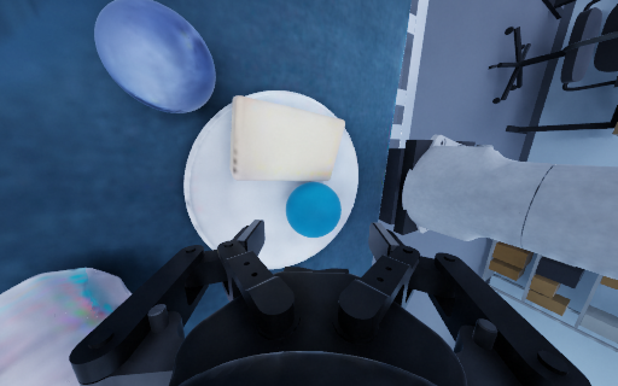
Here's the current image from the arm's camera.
Question: distance camera the bright blue ball at <321, 205>
Answer: 17.8 cm

Question: Check the photo: how much farther is the spot at pixel <455, 180> than the purple blue ball at <156, 39>?
Answer: 16.1 cm

Question: Which is closer to where the photo was taken from, the sponge at <266, 127> or the spot at pixel <433, 153>?
Answer: the sponge at <266, 127>

Question: Could you figure out which of the spot at pixel <134, 245> and the spot at pixel <412, 175> is farther away?
Answer: the spot at pixel <412, 175>

Question: Need depth of the spot at pixel <74, 284> from the camera.
Answer: 12.2 cm

